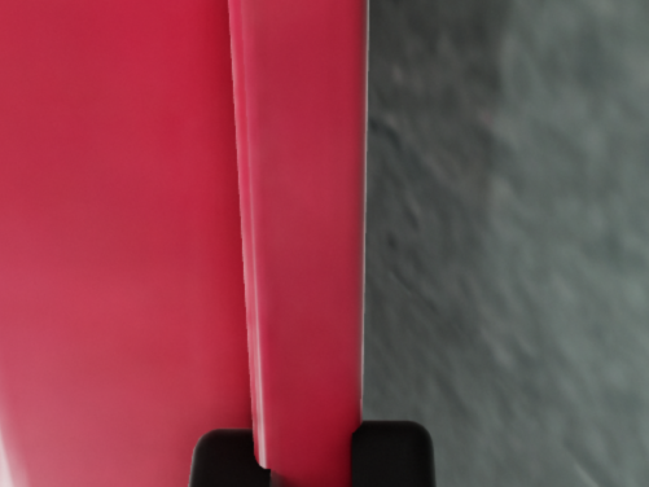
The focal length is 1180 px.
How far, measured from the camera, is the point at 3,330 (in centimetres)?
10.1

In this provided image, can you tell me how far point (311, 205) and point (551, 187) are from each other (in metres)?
0.040

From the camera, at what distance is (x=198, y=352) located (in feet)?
0.332

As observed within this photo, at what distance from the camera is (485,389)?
0.433ft

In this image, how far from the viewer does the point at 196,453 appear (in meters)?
0.092

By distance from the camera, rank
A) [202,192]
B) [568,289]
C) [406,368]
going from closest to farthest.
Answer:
1. [202,192]
2. [568,289]
3. [406,368]

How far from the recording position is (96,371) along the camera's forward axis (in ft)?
0.338

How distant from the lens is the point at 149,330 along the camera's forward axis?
10.0cm

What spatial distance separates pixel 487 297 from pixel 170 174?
0.155ft

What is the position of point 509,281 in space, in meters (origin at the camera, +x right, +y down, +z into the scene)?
(0.019, 0.004, 0.121)

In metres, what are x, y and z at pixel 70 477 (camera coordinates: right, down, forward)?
(-0.024, 0.022, 0.111)

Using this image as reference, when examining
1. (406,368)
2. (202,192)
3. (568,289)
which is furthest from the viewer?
(406,368)

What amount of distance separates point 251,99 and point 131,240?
0.090 feet

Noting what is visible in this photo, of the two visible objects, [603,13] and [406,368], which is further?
[406,368]

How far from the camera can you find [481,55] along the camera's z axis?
0.115m

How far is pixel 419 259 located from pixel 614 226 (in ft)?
0.126

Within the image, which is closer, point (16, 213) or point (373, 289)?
point (16, 213)

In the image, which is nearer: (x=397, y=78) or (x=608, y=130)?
(x=608, y=130)

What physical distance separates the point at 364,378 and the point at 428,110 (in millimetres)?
48

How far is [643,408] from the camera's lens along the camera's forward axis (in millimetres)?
106

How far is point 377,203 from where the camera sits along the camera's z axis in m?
0.145

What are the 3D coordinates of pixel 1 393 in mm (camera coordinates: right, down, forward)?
(-28, 13, 105)

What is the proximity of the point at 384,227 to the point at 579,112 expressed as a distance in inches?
1.78
